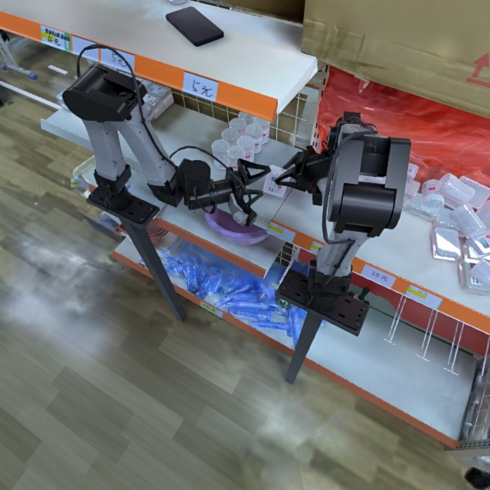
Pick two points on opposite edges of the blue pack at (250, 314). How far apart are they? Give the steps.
True size ≈ 21.2 cm
Edges: (228, 311), (272, 317)
Apparent size = √((272 − 228)² + (317 − 311)²) = 44 px
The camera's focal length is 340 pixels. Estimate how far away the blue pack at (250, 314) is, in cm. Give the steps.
Depth = focal length × true size ÷ apparent size = 340 × 21.2 ÷ 44 = 163.8 cm
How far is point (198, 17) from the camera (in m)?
0.794
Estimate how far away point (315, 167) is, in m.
0.768
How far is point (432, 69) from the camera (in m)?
0.612
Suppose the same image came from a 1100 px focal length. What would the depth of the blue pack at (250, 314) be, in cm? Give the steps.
Depth = focal length × true size ÷ apparent size = 1100 × 21.2 ÷ 44 = 530.0 cm
